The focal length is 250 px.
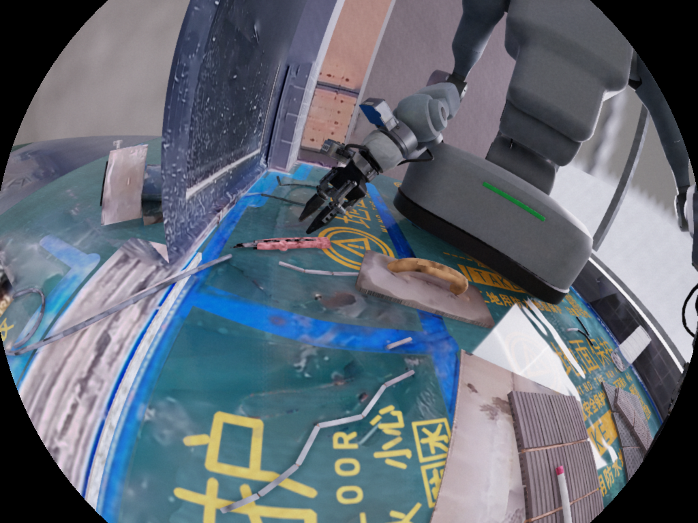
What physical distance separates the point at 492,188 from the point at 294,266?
1.404 feet

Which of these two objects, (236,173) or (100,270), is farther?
(236,173)

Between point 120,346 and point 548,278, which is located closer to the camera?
point 120,346

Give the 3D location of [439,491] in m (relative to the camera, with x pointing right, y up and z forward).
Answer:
(0.090, -0.228, 0.155)

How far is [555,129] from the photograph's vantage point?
1.097 ft

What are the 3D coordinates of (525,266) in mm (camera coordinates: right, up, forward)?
(397, -12, 455)

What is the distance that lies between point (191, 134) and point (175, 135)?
0.04m

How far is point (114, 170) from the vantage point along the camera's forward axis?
1.006 feet

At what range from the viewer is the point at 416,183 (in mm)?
558

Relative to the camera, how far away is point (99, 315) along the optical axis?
0.558 feet

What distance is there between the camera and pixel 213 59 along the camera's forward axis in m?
0.23

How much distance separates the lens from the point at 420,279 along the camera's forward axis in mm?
460

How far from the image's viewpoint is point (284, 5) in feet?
1.10

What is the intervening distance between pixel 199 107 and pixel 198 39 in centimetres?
10.4

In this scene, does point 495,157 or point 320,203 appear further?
point 495,157

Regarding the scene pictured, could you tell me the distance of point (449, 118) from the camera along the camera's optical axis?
0.43m

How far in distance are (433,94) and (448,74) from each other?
10.14 inches
